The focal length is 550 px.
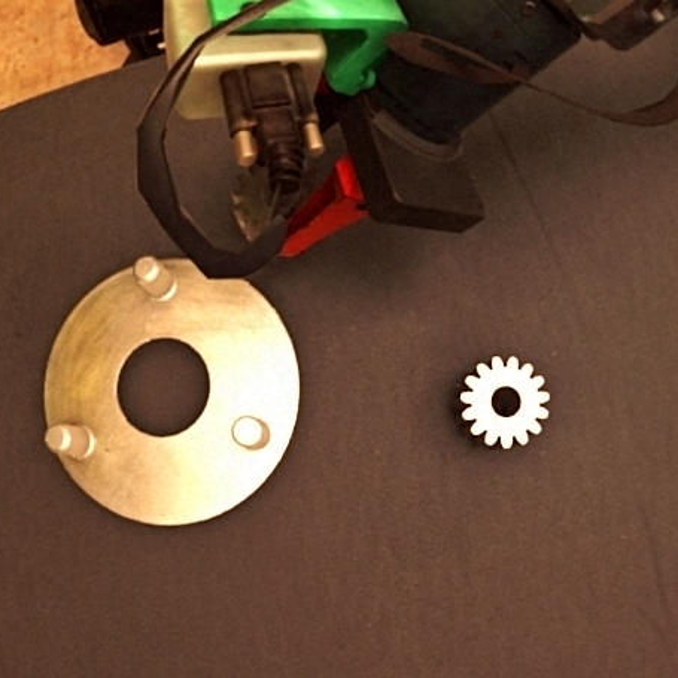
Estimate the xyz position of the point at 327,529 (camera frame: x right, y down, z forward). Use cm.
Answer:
(-0.6, 9.2, 25.7)

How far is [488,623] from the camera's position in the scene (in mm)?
243

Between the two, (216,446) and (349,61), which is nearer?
(349,61)

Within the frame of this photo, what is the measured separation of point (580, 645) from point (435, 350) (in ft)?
0.575

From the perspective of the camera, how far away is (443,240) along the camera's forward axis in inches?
11.48

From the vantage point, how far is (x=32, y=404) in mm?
273

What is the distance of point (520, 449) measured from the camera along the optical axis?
26.4 centimetres

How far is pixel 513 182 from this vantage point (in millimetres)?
300

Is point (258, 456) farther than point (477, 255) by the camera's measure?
No

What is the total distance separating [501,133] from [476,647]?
287mm

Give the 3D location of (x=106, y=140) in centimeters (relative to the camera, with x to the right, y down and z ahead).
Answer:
(-14.8, -12.2, 31.3)

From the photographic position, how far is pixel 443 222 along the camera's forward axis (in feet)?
0.592

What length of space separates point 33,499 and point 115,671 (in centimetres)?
10.1

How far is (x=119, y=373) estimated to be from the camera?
27.1cm

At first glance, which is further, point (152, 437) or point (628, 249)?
point (628, 249)

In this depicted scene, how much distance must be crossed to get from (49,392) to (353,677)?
21.1 centimetres

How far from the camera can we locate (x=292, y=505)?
260 mm
